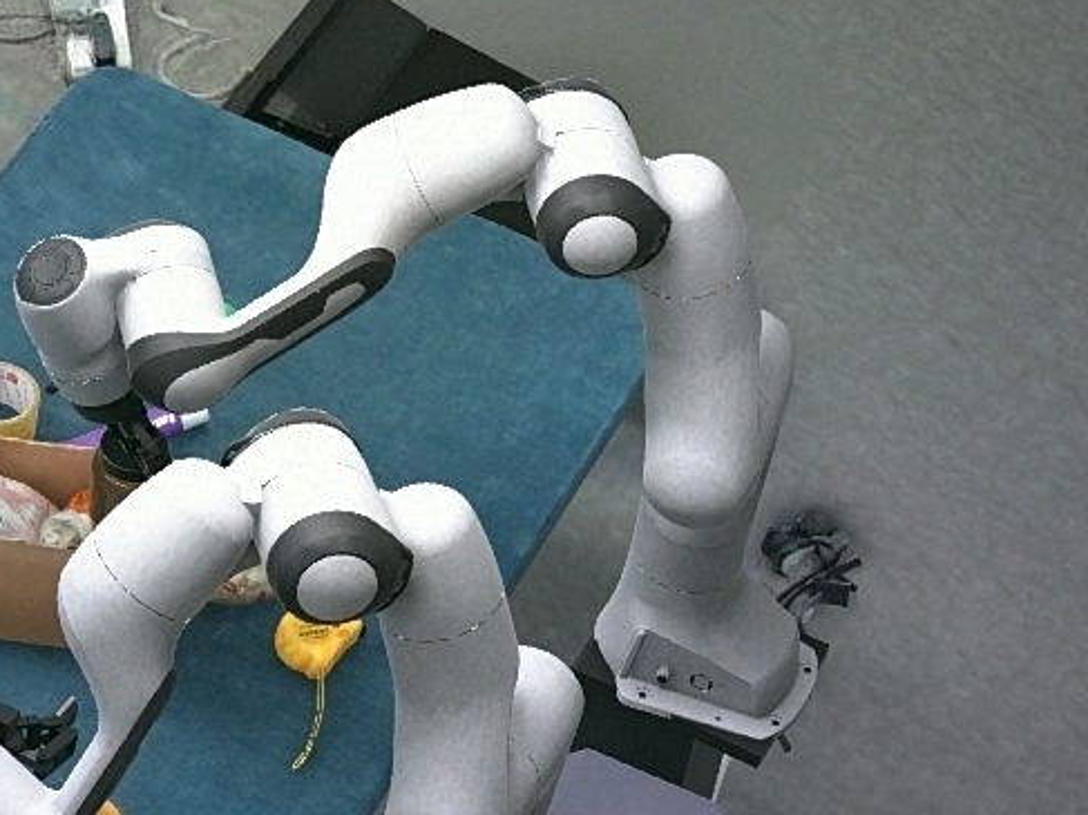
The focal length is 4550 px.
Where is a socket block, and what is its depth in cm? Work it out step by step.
Pixel: (101, 45)
Endpoints: (51, 15), (124, 10)
Span in the image = √((124 − 51)² + (15 − 10)²) = 73 px
Real span ≈ 10.1 cm
Depth = focal length × real span ÷ span in the image = 4550 × 10.1 ÷ 73 = 629.5 cm
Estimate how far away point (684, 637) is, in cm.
443.1
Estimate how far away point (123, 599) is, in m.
3.74
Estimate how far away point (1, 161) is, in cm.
602.6
